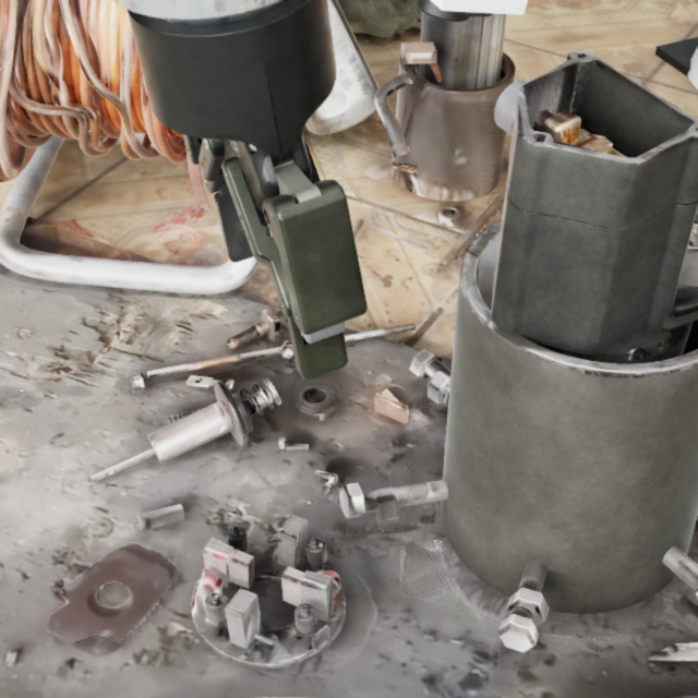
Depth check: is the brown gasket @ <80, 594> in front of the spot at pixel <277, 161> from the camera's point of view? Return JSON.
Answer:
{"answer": false}
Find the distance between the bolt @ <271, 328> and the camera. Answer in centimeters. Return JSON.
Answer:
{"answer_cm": 83.0}
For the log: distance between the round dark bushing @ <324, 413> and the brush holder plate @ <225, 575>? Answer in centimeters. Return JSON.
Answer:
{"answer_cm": 14.3}
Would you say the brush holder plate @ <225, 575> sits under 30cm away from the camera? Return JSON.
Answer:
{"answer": false}
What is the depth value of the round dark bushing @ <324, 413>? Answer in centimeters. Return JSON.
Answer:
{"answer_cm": 77.3}
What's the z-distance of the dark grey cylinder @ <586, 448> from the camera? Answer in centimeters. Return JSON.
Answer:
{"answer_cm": 59.8}
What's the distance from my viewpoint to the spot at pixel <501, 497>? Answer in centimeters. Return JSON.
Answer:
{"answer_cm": 64.0}
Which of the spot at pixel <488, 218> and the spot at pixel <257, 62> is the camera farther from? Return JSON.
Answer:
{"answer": "spot at pixel <488, 218>"}
